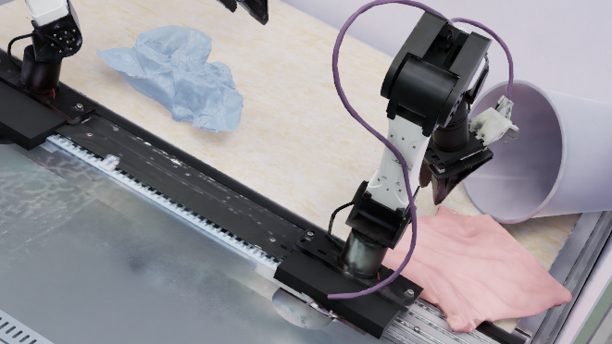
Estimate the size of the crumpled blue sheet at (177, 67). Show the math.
Actual size ≈ 23.6 cm
Edges: (137, 35), (240, 117)
Size in the image = √((240 - 137)² + (117 - 35)²) = 132 px
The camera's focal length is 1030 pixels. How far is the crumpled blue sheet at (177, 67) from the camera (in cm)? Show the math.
Distance from the camera = focal length × actual size / size in the image = 1030 × 23.6 / 132 = 184.2 cm
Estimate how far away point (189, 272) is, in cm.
147.6
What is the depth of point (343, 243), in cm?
158.9
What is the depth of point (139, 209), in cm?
155.9
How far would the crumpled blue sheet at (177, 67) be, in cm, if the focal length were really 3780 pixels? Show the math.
Distance from the camera = focal length × actual size / size in the image = 3780 × 23.6 / 132 = 675.8 cm
